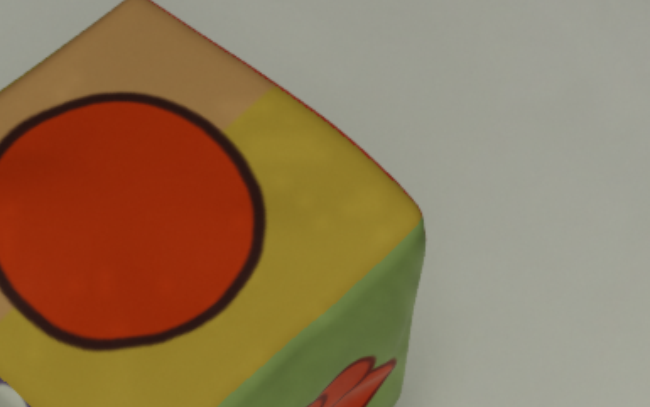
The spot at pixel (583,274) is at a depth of 52.7 centimeters.
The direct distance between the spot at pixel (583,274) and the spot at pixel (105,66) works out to 12.1 centimeters.
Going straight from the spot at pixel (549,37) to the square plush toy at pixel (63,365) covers 17.3 centimeters.
